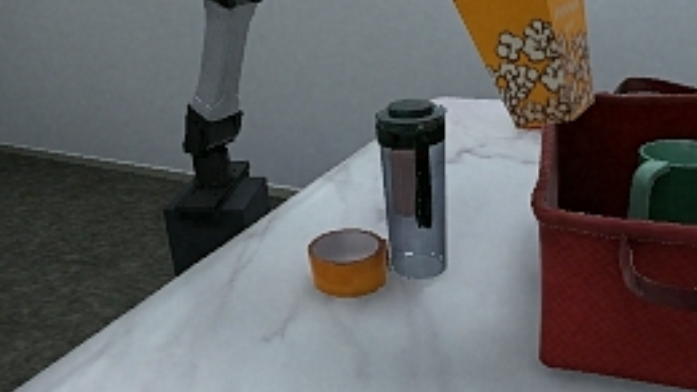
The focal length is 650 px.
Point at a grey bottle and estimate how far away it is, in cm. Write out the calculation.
Position in the image: (398, 138)
Edges: (411, 99), (411, 279)
Apparent size = 279 - 99 = 180 px
Actual size ≈ 21.5 cm
Distance = focal length * actual size / apparent size = 650 * 21.5 / 180 = 77.6 cm
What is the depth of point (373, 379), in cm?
62.6
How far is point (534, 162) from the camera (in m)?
1.075
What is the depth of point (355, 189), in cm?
106.2
